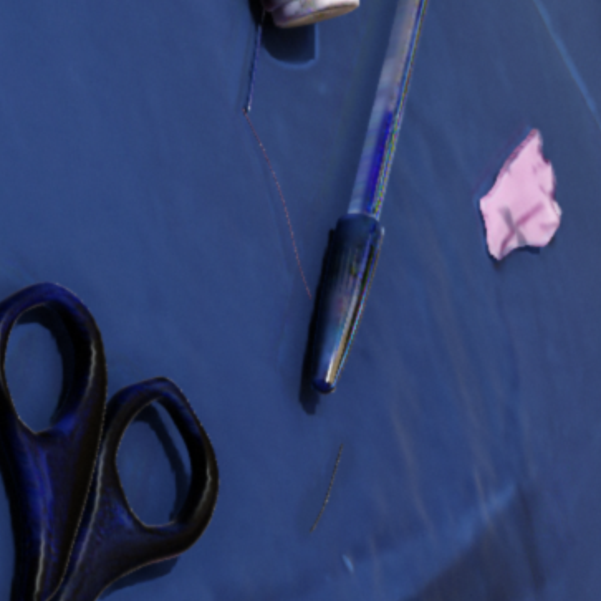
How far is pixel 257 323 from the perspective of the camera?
610 mm

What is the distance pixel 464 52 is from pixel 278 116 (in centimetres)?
8.6

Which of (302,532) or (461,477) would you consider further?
(461,477)

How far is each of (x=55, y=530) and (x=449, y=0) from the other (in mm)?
219

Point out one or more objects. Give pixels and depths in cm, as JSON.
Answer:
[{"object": "clear pen", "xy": [363, 191], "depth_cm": 63.9}, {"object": "small pink scrap", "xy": [527, 211], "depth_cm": 70.7}]

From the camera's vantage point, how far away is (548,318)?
710 millimetres

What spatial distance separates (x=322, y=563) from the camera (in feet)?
2.012

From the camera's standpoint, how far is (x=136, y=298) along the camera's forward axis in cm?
57.8

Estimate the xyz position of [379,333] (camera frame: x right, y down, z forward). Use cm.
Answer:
(1.8, 0.8, 64.7)

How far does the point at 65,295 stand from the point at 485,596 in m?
0.163

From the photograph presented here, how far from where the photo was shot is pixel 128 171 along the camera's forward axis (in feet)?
1.912

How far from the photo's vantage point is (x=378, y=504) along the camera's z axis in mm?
634

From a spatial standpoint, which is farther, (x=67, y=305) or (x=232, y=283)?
(x=232, y=283)

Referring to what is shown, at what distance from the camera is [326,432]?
24.54 inches

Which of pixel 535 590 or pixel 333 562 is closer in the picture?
pixel 333 562

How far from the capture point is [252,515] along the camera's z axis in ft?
1.955

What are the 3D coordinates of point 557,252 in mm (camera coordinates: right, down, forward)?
(65, -12, 720)

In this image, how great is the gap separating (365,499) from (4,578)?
122 millimetres
